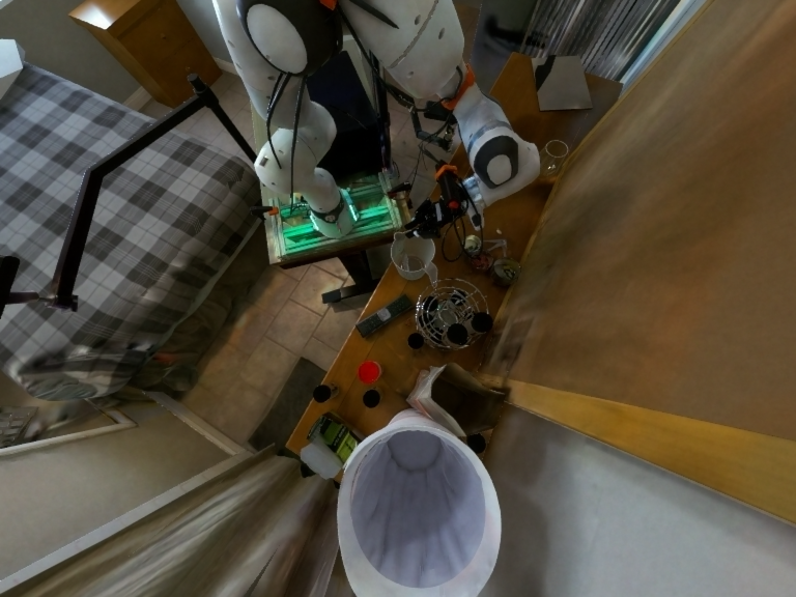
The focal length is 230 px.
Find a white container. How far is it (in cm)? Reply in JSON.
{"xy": [413, 524], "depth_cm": 44.1}
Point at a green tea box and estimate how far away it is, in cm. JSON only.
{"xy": [330, 466], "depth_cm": 54.2}
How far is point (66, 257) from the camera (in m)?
0.56
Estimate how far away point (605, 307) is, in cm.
32.5
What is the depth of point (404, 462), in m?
0.63
